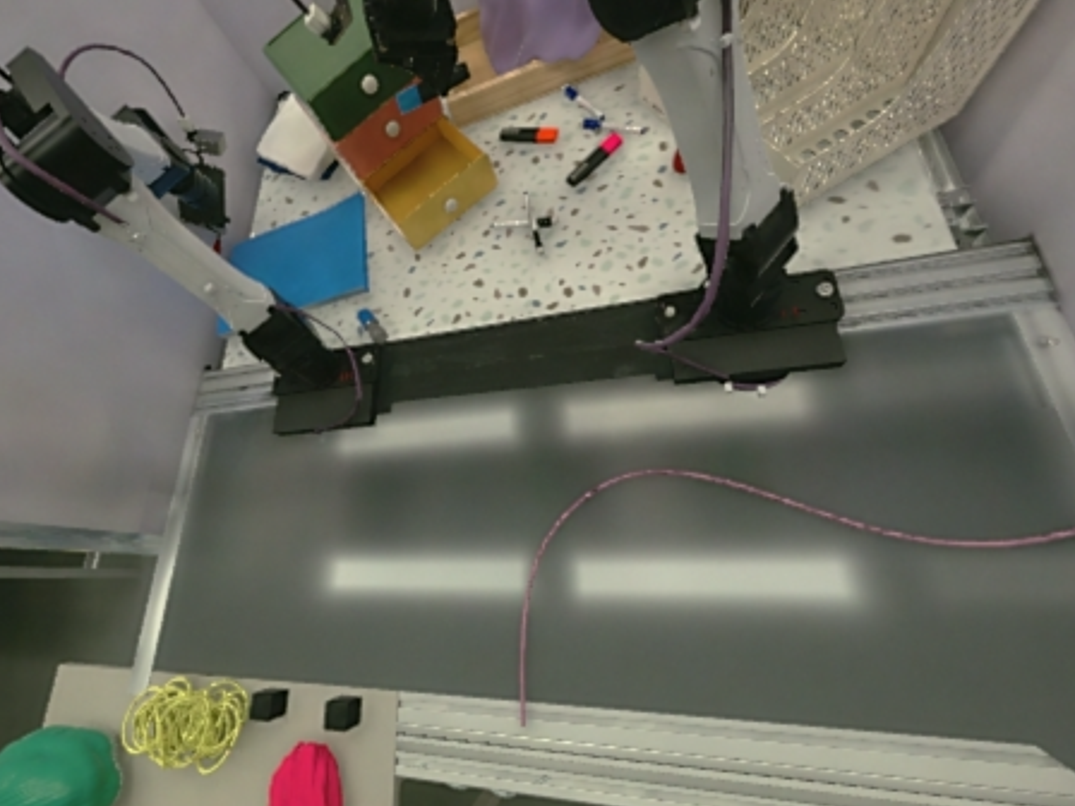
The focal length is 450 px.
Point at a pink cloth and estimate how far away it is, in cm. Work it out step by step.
Pixel: (301, 804)
Edge pixels: (268, 803), (343, 803)
Apparent size = 343 − 268 = 75 px
Actual size ≈ 8.7 cm
Distance from the camera = focal length × actual size / apparent size = 450 × 8.7 / 75 = 52.2 cm
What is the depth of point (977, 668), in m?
0.411
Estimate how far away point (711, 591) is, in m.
0.493
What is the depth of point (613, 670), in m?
0.498
